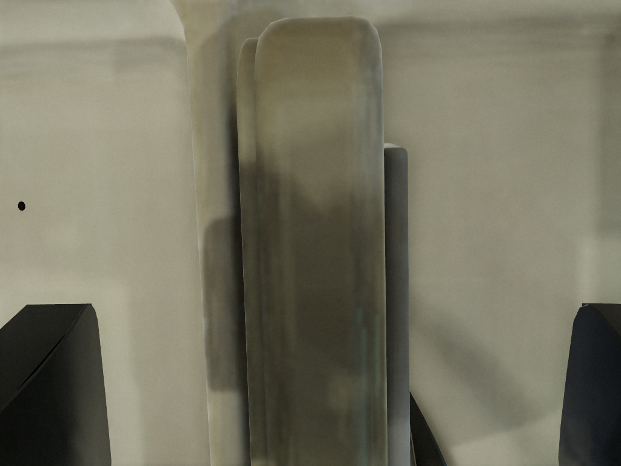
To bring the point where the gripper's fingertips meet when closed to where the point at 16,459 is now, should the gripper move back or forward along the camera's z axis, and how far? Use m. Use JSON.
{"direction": "back", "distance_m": 0.024}

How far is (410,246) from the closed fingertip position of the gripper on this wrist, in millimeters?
59

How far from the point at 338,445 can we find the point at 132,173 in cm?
7.8

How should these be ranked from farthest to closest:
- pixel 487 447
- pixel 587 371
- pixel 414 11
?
pixel 487 447 → pixel 414 11 → pixel 587 371

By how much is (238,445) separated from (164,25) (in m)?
0.07

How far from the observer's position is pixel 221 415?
86 millimetres

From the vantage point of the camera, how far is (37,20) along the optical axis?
0.11m

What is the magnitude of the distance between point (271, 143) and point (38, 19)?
0.06 metres

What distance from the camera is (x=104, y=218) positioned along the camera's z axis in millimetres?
129

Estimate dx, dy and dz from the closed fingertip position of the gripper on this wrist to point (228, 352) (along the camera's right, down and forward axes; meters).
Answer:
(-0.013, -0.002, 0.014)

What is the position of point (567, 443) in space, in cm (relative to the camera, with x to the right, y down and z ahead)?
(2.6, 2.1, 6.7)

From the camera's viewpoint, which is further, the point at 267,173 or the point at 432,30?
the point at 432,30

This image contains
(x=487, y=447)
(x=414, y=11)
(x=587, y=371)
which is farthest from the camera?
(x=487, y=447)

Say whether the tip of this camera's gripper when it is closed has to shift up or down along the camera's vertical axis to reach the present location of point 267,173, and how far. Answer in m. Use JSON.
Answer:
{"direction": "up", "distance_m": 0.023}

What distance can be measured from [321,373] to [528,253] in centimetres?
7.0

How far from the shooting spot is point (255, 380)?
69mm

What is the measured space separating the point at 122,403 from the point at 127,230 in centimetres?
3.5

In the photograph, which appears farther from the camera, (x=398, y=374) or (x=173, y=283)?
(x=173, y=283)

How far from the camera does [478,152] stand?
12.2 cm

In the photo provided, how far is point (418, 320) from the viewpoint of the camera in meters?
0.13

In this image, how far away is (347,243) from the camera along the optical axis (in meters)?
0.07

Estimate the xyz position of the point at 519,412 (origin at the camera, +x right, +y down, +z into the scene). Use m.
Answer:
(0.040, 0.035, 0.128)

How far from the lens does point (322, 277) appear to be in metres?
0.07

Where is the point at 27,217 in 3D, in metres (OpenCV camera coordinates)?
(-0.055, -0.003, 0.130)

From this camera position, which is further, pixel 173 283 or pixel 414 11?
pixel 173 283

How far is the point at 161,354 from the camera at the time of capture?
132mm
